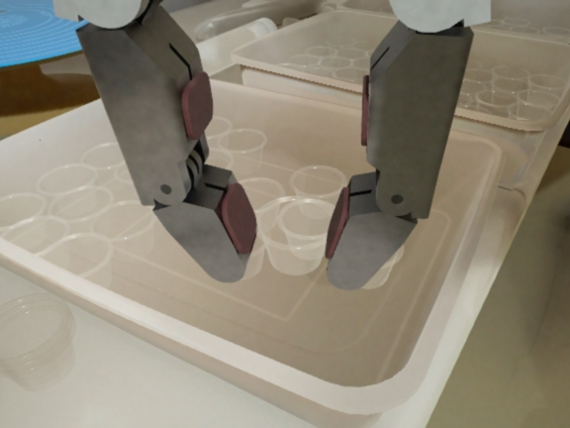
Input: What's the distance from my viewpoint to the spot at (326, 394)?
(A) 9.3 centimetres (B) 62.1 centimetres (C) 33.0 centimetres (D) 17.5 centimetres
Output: D
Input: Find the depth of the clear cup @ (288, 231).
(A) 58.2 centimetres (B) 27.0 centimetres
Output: B
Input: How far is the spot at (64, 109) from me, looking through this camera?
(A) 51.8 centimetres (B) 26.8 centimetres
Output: A
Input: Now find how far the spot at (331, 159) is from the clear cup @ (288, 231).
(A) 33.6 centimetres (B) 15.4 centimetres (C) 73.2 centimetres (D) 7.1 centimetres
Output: B
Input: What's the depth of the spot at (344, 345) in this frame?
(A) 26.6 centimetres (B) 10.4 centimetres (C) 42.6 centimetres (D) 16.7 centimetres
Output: A
